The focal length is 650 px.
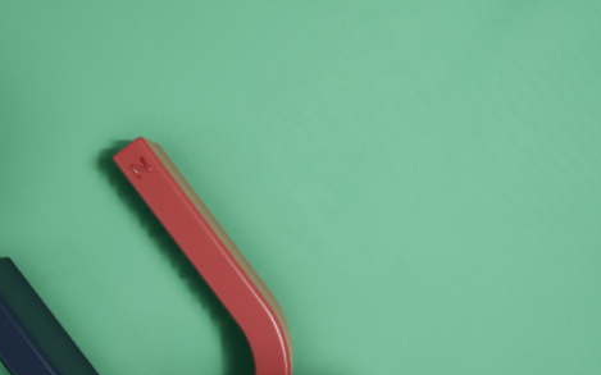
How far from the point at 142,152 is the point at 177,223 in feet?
0.062

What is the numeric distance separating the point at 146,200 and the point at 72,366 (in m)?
0.047

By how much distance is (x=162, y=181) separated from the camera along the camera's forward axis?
15.9 centimetres

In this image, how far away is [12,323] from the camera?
15.9 cm

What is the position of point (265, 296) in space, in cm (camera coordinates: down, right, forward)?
(2.7, -0.9, 16.4)

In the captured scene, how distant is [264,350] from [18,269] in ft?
0.234

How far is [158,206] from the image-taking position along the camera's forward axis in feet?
0.522

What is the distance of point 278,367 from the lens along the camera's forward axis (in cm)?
15.7

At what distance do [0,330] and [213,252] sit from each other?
5.3cm

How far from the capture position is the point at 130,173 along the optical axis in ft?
0.523

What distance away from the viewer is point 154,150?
164mm

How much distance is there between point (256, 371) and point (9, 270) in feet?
0.230

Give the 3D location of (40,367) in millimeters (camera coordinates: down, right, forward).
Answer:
(43, -61, 158)

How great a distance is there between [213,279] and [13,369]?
0.168 ft

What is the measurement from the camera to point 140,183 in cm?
15.9

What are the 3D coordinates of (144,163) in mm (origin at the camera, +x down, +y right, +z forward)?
(-6, -37, 159)

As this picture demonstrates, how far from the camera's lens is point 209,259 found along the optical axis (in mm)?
158

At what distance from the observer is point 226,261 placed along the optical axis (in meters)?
0.158
